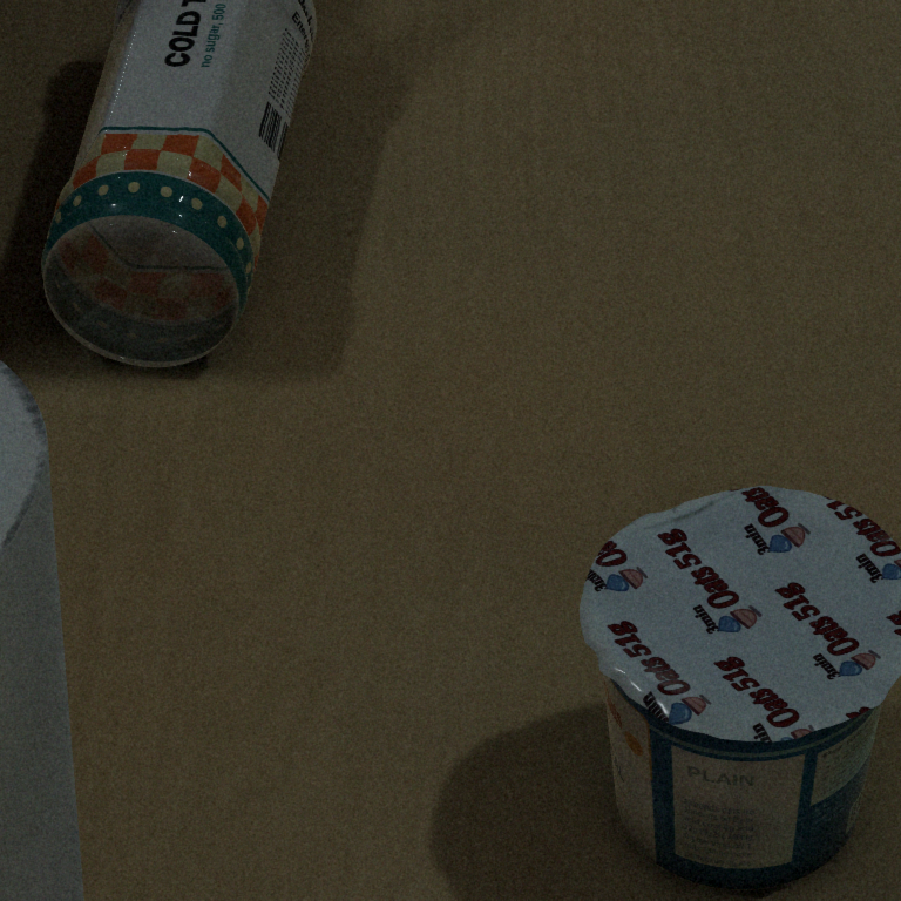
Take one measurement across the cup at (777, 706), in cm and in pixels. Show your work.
True size ≈ 11.4 cm
Edge pixels: (733, 489), (811, 873)
Size in pixels = √((811 − 733)² + (873 − 489)²) = 392 px
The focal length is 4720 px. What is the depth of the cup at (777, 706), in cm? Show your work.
Depth = focal length × true size ÷ size in pixels = 4720 × 11.4 ÷ 392 = 137.3 cm
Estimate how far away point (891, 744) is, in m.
1.412
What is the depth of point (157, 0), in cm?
156.2
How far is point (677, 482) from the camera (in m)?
1.491
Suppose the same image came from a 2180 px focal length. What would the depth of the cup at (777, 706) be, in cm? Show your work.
Depth = focal length × true size ÷ size in pixels = 2180 × 11.4 ÷ 392 = 63.4 cm
